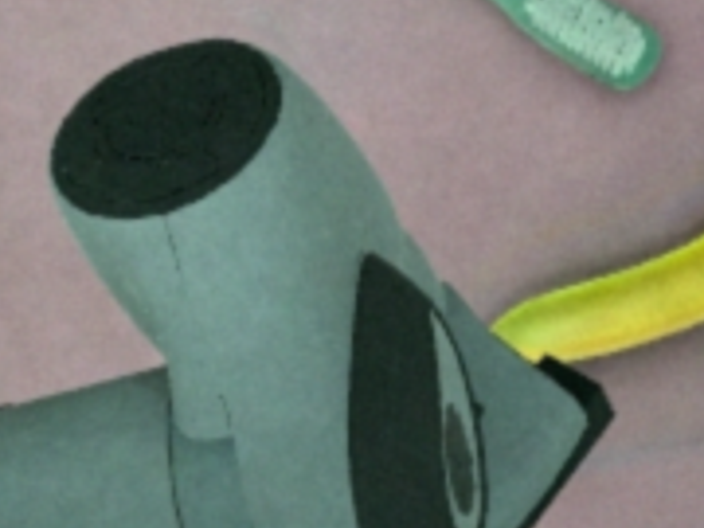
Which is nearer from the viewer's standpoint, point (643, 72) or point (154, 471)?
point (154, 471)

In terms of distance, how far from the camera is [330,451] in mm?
516

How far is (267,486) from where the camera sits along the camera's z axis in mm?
516

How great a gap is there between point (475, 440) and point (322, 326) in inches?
2.88

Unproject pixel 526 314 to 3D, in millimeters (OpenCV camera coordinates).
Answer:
(82, 24, 909)

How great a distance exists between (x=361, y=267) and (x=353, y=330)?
0.082ft

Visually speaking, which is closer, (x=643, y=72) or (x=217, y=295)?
(x=217, y=295)

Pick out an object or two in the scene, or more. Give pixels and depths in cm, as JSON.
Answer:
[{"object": "green brush", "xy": [592, 48], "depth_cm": 95.3}, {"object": "yellow banana", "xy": [592, 326], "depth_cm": 90.1}]

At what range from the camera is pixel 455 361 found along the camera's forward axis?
1.909ft

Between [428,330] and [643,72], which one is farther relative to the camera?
[643,72]

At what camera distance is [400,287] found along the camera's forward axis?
55.7 centimetres

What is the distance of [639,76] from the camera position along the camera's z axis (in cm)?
96.0

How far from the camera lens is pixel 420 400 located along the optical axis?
0.532m

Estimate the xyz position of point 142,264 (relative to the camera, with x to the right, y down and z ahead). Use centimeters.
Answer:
(-5.6, 0.0, 53.2)

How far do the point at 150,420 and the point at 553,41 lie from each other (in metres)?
0.486

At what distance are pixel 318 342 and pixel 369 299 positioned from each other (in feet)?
0.086

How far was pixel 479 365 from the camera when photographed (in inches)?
25.24

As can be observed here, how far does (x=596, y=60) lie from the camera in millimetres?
957
